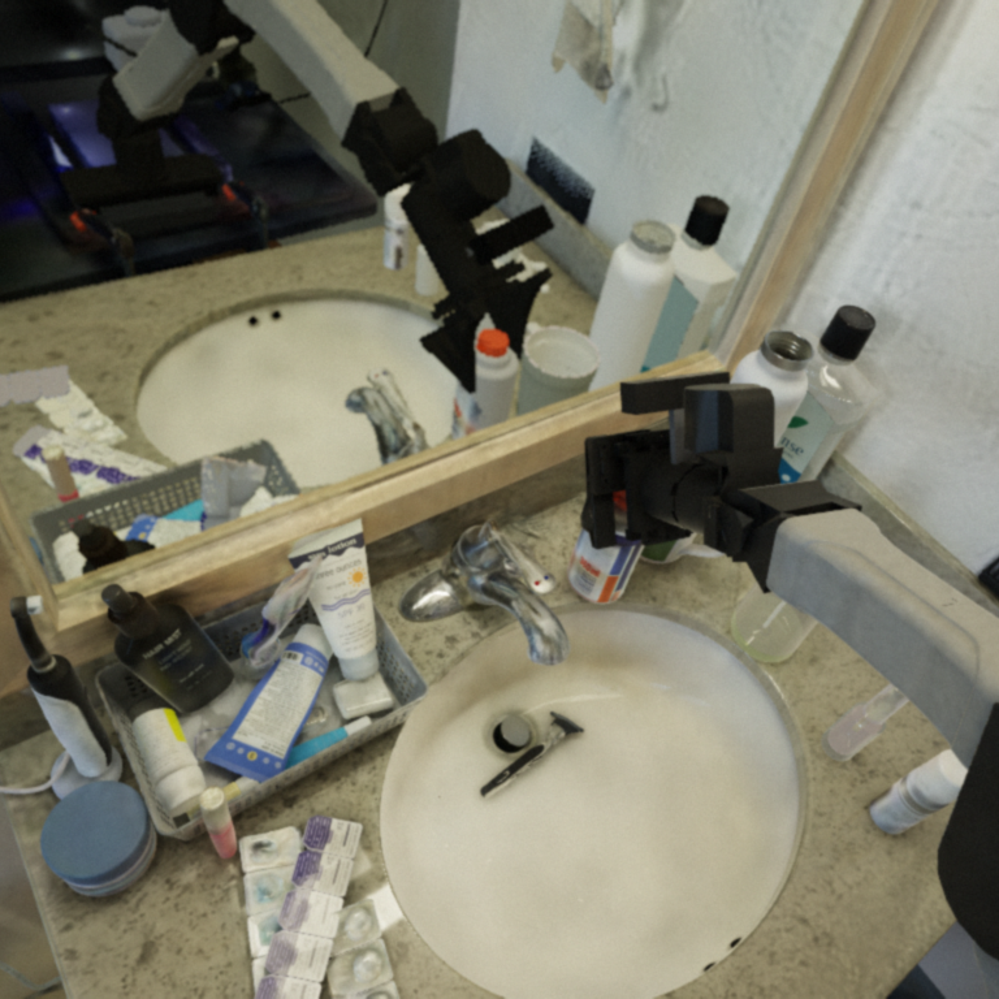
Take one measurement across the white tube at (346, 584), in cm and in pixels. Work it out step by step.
Actual size: about 11.1 cm
Endpoints: (323, 536), (375, 644)
Size in the image = sqrt((375 - 323)^2 + (644 - 536)^2) = 120 px
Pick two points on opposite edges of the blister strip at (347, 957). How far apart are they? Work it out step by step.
Actual size: about 4.2 cm
Endpoints: (327, 963), (384, 948)
Size in the image = sqrt((384 - 327)^2 + (963 - 948)^2) = 59 px
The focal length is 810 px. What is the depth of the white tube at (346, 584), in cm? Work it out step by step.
Distance from the camera = focal length * actual size / size in the image = 810 * 11.1 / 120 = 74.9 cm
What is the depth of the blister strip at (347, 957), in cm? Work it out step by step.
Distance from the camera = focal length * actual size / size in the image = 810 * 4.2 / 59 = 57.7 cm
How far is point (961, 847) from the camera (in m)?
0.39
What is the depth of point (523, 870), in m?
0.81
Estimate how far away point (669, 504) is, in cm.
65.6
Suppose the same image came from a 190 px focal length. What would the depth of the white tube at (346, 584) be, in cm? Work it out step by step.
Distance from the camera = focal length * actual size / size in the image = 190 * 11.1 / 120 = 17.6 cm
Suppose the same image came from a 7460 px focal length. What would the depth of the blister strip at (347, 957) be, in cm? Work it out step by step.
Distance from the camera = focal length * actual size / size in the image = 7460 * 4.2 / 59 = 531.1 cm
